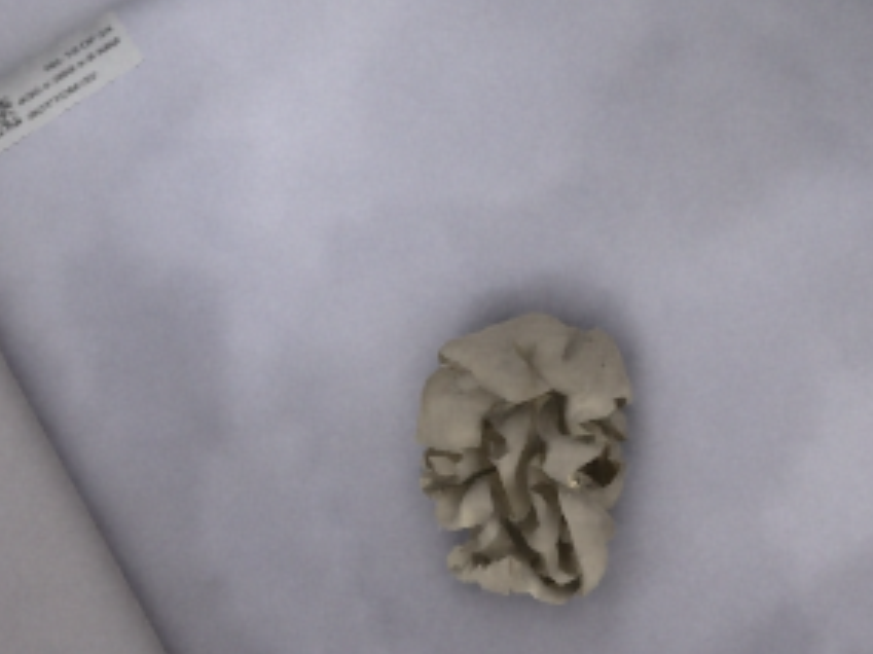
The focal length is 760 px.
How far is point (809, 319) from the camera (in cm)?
26.7
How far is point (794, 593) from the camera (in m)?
0.251
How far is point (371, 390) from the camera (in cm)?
26.6
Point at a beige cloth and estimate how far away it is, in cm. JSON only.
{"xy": [547, 476], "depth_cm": 23.3}
